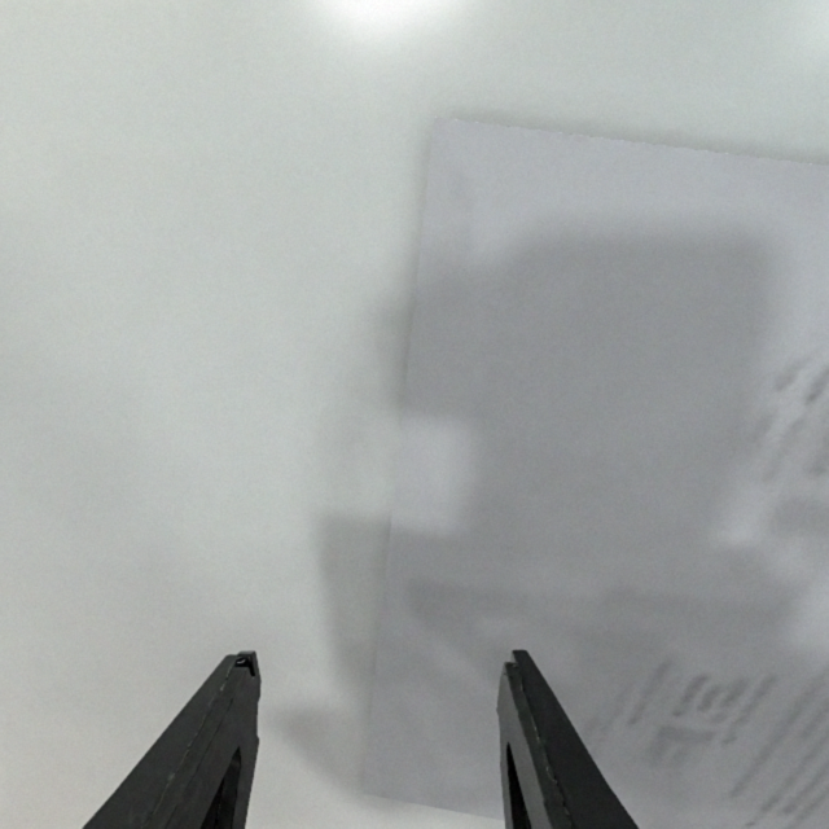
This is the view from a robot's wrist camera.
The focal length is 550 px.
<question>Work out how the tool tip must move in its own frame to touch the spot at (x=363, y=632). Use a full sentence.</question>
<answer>The TCP reaches the spot at (x=363, y=632) after a tool-frame translation of 0.7 cm left, 3.5 cm down and 3.5 cm forward.</answer>
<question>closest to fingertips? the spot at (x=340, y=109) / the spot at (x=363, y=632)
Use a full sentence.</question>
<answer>Given the spot at (x=340, y=109) and the spot at (x=363, y=632), the closer one to the gripper is the spot at (x=363, y=632).</answer>
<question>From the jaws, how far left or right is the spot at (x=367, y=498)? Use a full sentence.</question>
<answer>I need to move sideways to line up with the spot at (x=367, y=498), and the move is 0.4 cm left.</answer>
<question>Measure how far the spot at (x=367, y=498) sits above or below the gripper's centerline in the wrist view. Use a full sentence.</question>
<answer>To line the gripper up with the spot at (x=367, y=498) in its own frame, it must move 1.3 cm up.</answer>
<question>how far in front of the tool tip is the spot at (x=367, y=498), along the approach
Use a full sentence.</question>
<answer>Along the tool axis, the spot at (x=367, y=498) sits beyond the tool tip by 3.5 cm.</answer>
